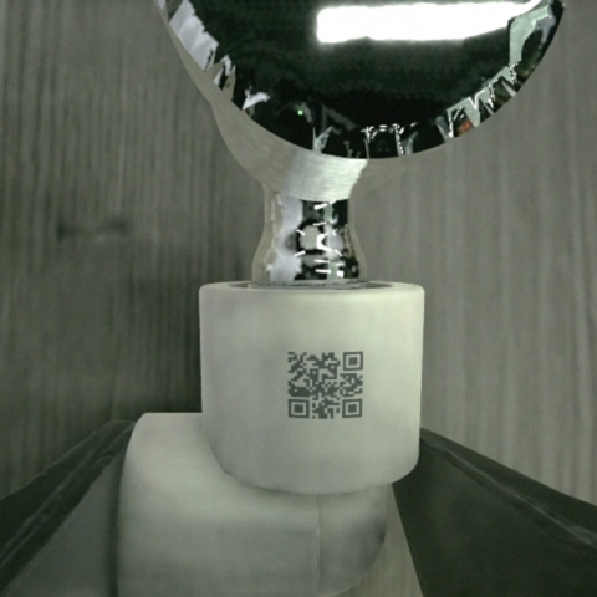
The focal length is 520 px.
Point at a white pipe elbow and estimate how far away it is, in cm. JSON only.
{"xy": [285, 459], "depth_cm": 7.3}
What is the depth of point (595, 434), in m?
0.137
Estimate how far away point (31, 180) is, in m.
0.124
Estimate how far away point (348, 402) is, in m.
0.072
